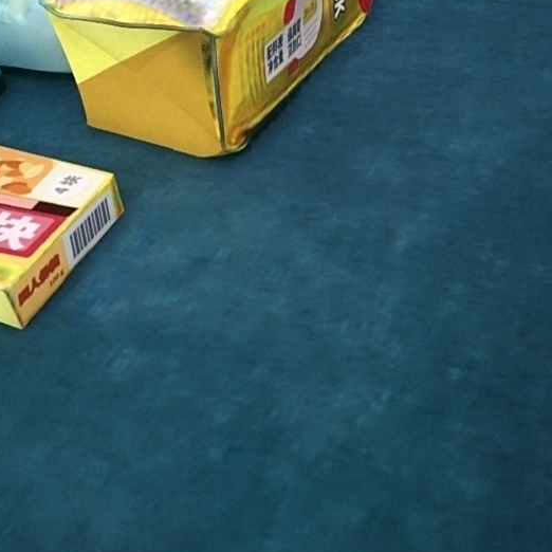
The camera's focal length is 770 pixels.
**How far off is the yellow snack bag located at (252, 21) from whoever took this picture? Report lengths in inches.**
13.5 inches

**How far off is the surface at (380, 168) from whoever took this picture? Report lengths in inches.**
13.9 inches

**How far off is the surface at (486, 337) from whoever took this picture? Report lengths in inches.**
10.9 inches

